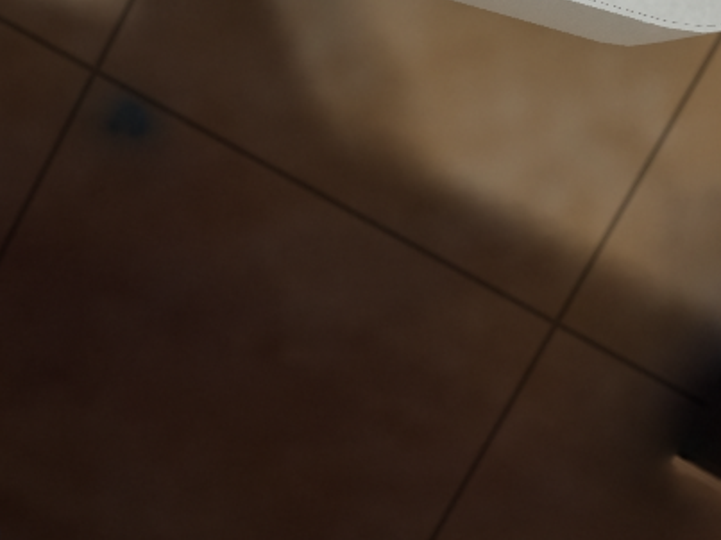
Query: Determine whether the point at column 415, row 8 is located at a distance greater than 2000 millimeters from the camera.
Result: No
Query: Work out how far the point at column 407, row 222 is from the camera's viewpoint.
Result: The range from the camera to the point at column 407, row 222 is 1028 millimeters.
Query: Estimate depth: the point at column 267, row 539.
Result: The depth of the point at column 267, row 539 is 1069 millimeters.
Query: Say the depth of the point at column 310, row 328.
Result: The point at column 310, row 328 sits 1043 millimeters from the camera.
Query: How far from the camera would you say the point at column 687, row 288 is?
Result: Relative to the camera, the point at column 687, row 288 sits at a depth of 1025 millimeters.
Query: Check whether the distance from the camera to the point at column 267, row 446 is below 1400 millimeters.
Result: Yes
